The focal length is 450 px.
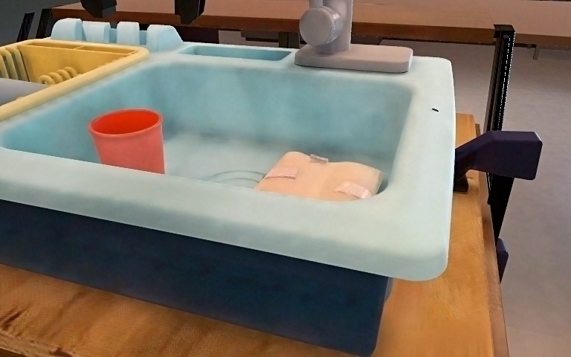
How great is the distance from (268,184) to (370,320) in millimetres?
109

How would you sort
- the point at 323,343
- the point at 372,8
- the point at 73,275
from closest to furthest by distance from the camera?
the point at 323,343 → the point at 73,275 → the point at 372,8

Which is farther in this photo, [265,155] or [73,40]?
[73,40]

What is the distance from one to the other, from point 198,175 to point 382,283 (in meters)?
0.18

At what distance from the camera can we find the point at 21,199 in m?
0.19

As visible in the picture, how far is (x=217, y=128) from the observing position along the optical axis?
369mm

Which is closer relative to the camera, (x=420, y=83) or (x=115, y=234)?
(x=115, y=234)

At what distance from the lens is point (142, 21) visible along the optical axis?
0.62 meters

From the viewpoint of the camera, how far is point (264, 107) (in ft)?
1.14

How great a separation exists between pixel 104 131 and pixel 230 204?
0.446 ft

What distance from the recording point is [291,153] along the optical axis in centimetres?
30.5

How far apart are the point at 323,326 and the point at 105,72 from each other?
239 millimetres

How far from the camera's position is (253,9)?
0.62 m

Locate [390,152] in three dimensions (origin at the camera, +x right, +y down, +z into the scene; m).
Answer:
(0.075, -0.018, 0.321)

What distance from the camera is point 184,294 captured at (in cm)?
21.6

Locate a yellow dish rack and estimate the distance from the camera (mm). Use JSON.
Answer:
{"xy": [62, 62], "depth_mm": 380}

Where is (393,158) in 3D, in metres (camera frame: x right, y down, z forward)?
(0.076, -0.014, 0.315)

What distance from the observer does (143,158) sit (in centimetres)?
25.3
